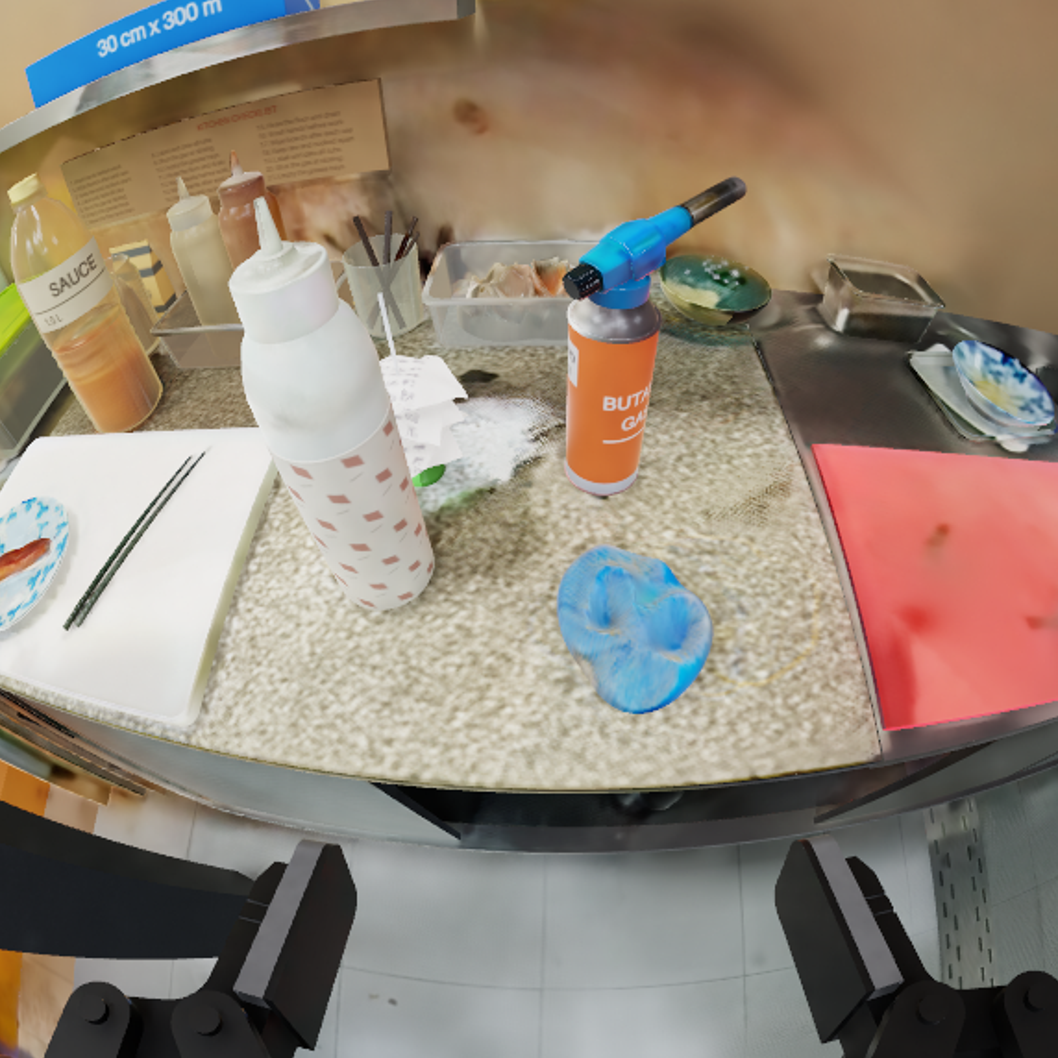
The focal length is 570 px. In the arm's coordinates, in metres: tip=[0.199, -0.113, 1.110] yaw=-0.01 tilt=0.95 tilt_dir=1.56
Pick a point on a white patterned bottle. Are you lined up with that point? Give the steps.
White patterned bottle: pixel (363, 468)
Spot straight below the gripper: (554, 888)
Error right in the image ≈ -0.107 m
Error up in the image ≈ 0.198 m
Image right, in the arm's axes = (cos(yaw), sin(yaw)) = (cos(-0.01), sin(-0.01)) = (1.000, -0.010)
Image up, in the arm's axes = (-sin(yaw), cos(yaw)) = (0.010, 1.000)
Move = error right · image right + error up · image up = -0.107 · (1.000, -0.010) + 0.198 · (0.010, 1.000) = (-0.105, 0.199) m
New position = tip + move = (0.199, -0.113) + (-0.105, 0.199) = (0.094, 0.086) m
Distance to move = √((-0.105)² + 0.199²) = 0.225 m
Lined up (within 0.02 m)? 0.225 ≥ 0.02, so no
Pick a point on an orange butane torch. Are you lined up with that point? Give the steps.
Orange butane torch: pixel (624, 376)
Spot straight below the gripper: (554, 888)
Error right in the image ≈ 0.046 m
Error up in the image ≈ 0.302 m
Image right, in the arm's axes = (cos(yaw), sin(yaw)) = (cos(-0.01), sin(-0.01)) = (1.000, -0.010)
Image up, in the arm's axes = (-sin(yaw), cos(yaw)) = (0.010, 1.000)
Move = error right · image right + error up · image up = 0.046 · (1.000, -0.010) + 0.302 · (0.010, 1.000) = (0.049, 0.302) m
New position = tip + move = (0.199, -0.113) + (0.049, 0.302) = (0.248, 0.189) m
Distance to move = √(0.049² + 0.302²) = 0.306 m
Lined up (within 0.02 m)? 0.306 ≥ 0.02, so no
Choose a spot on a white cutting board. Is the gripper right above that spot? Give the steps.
White cutting board: pixel (182, 570)
Spot straight below the gripper: (554, 888)
Error right in the image ≈ -0.313 m
Error up in the image ≈ 0.203 m
Image right, in the arm's axes = (cos(yaw), sin(yaw)) = (cos(-0.01), sin(-0.01)) = (1.000, -0.010)
Image up, in the arm's axes = (-sin(yaw), cos(yaw)) = (0.010, 1.000)
Move = error right · image right + error up · image up = -0.313 · (1.000, -0.010) + 0.203 · (0.010, 1.000) = (-0.311, 0.206) m
New position = tip + move = (0.199, -0.113) + (-0.311, 0.206) = (-0.112, 0.093) m
Distance to move = √((-0.311)² + 0.206²) = 0.373 m
Lined up (within 0.02 m)? 0.373 ≥ 0.02, so no
